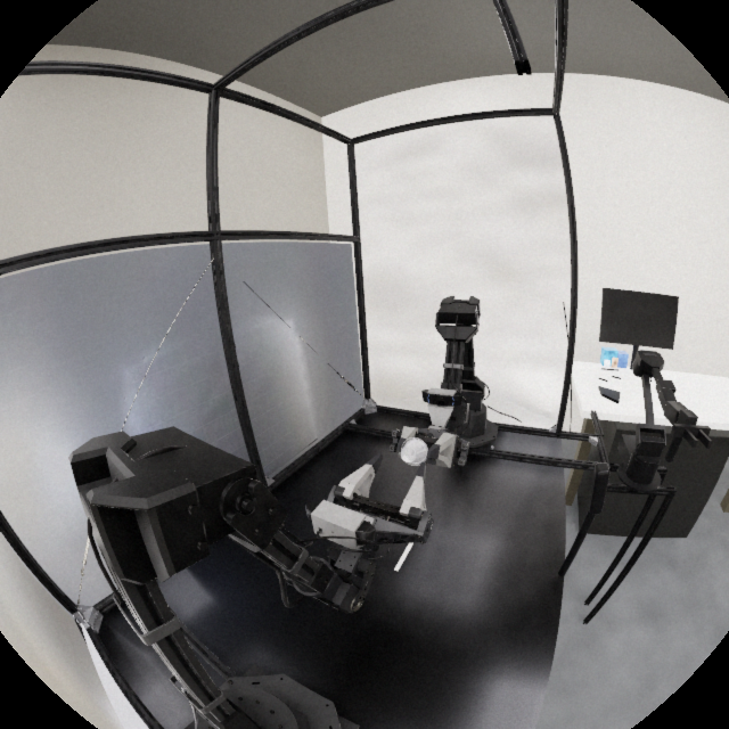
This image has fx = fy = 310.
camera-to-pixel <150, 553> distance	10.1 cm
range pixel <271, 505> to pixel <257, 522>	1.2 cm
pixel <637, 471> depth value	56.6 cm
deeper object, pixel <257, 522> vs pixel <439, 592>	pixel <439, 592>
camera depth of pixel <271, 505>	14.8 cm
